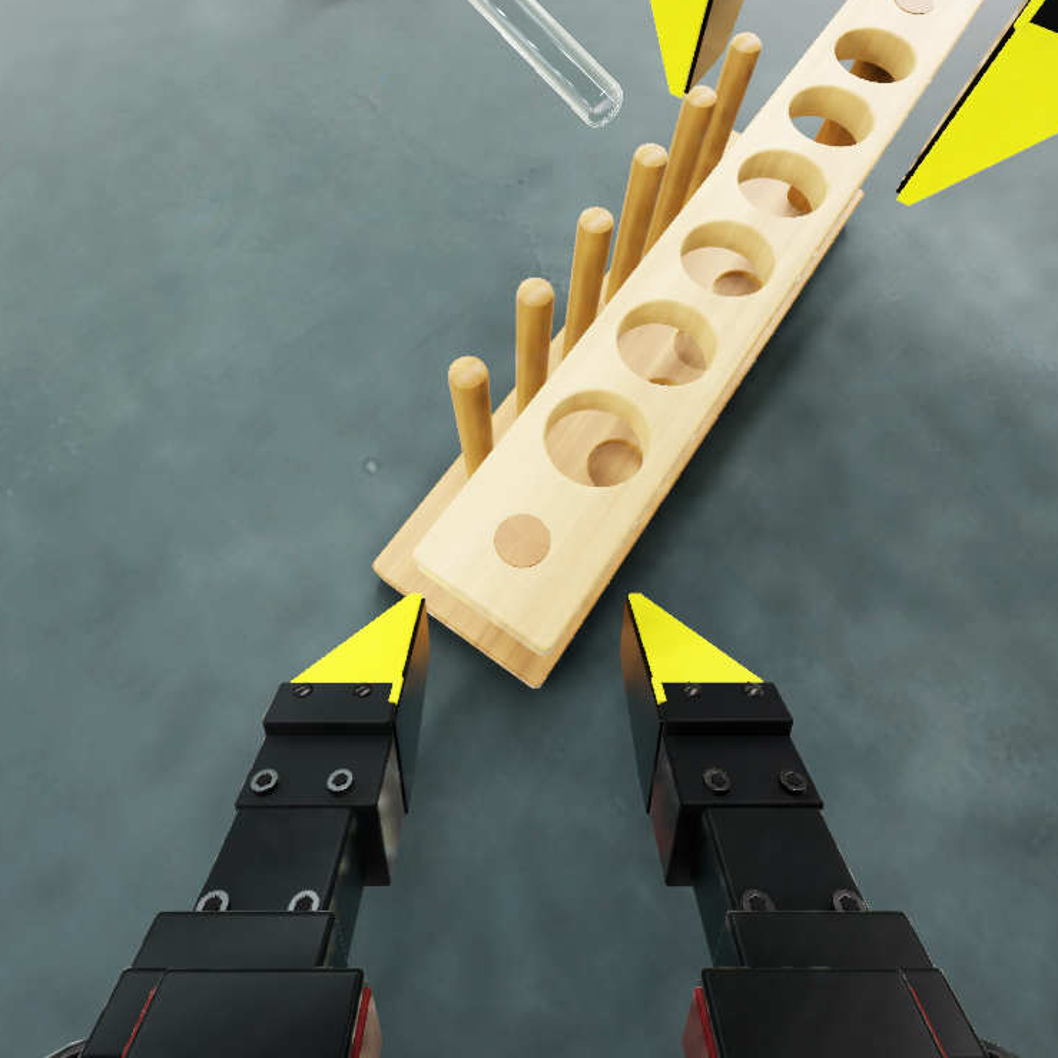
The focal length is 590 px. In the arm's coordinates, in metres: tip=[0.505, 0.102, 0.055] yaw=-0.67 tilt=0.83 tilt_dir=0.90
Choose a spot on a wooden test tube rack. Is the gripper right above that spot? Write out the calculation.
Wooden test tube rack: pixel (614, 438)
Spot straight below the gripper: (523, 651)
Offset right in the picture ≈ 0.032 m
Offset up in the picture ≈ 0.072 m
Picture right, in the arm's axes = (cos(yaw), sin(yaw)) = (cos(-0.67), sin(-0.67)) = (0.784, -0.621)
Picture up, in the arm's axes = (-sin(yaw), cos(yaw)) = (0.621, 0.784)
Move = offset right × picture right + offset up × picture up = 0.032 × (0.784, -0.621) + 0.072 × (0.621, 0.784) = (0.070, 0.037) m
Target = tip + move = (0.505, 0.102) + (0.070, 0.037) = (0.575, 0.139) m
Length of the move = √(0.070² + 0.037²) = 0.079 m
Lined up (within 0.02 m)? 0.079 ≥ 0.02, so no
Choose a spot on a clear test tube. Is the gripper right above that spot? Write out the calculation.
Clear test tube: pixel (508, 3)
Spot straight below the gripper: (523, 651)
Offset right in the picture ≈ -0.006 m
Offset up in the picture ≈ 0.288 m
Picture right, in the arm's axes = (cos(yaw), sin(yaw)) = (cos(-0.67), sin(-0.67)) = (0.784, -0.621)
Picture up, in the arm's axes = (-sin(yaw), cos(yaw)) = (0.621, 0.784)
Move = offset right × picture right + offset up × picture up = -0.006 × (0.784, -0.621) + 0.288 × (0.621, 0.784) = (0.174, 0.230) m
Target = tip + move = (0.505, 0.102) + (0.174, 0.230) = (0.679, 0.332) m
Length of the move = √(0.174² + 0.230²) = 0.288 m
Lined up (within 0.02 m)? 0.288 ≥ 0.02, so no
